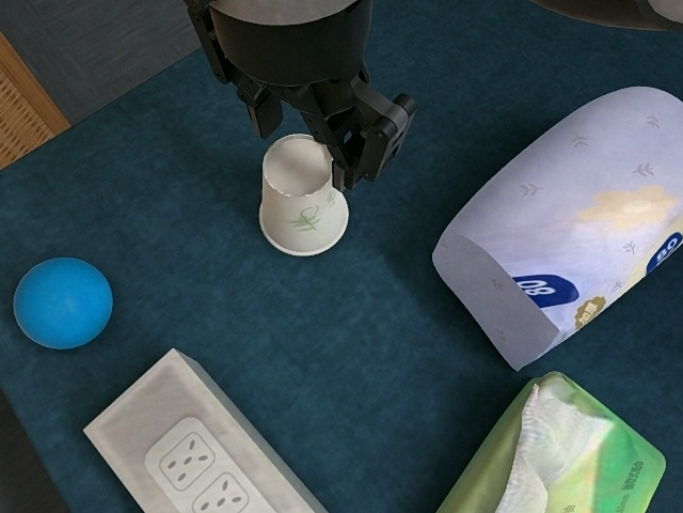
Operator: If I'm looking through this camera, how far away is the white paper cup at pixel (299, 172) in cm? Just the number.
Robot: 42.0
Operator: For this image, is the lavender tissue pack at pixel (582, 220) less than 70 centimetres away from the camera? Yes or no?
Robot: Yes.
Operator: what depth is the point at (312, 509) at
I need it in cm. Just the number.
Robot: 36.2
